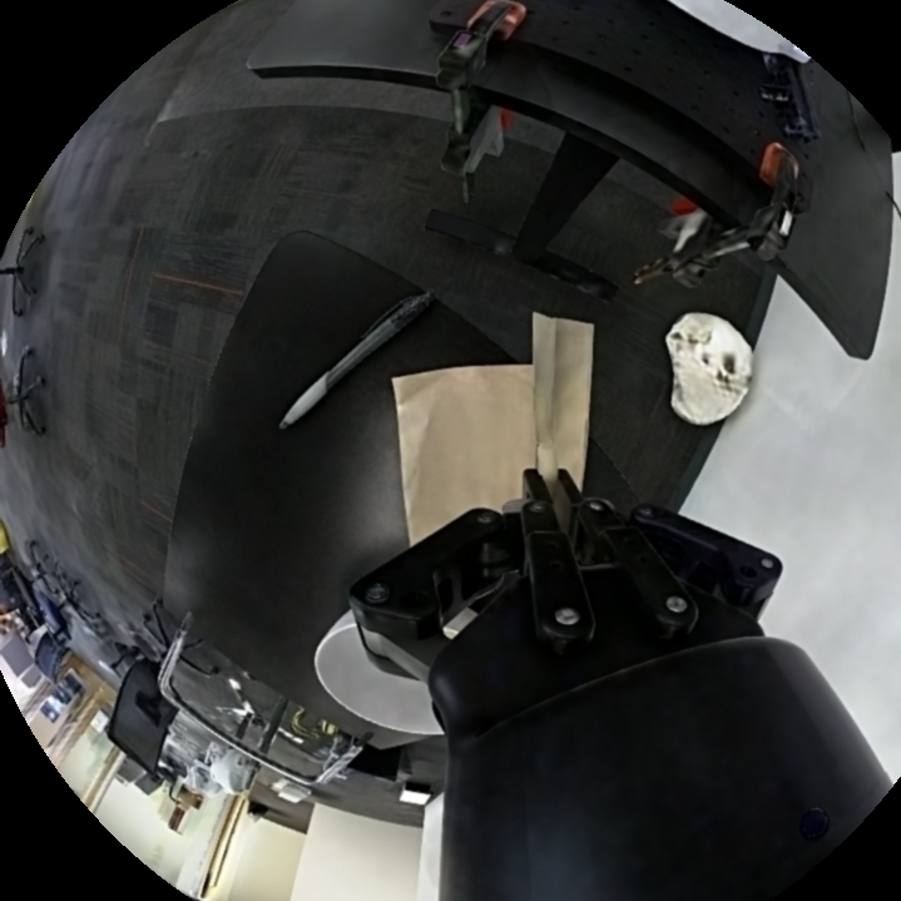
Operator: Along the tool's pointing axis, how far past the tip is the pen located at 395,323? Reply in plain English.
Robot: 7.5cm ahead.
Operator: pointing at the pen located at 395,323: required horizontal and vertical move
Reply in plain English.
Robot: Adjust 8.4cm to the left and 7.8cm up.
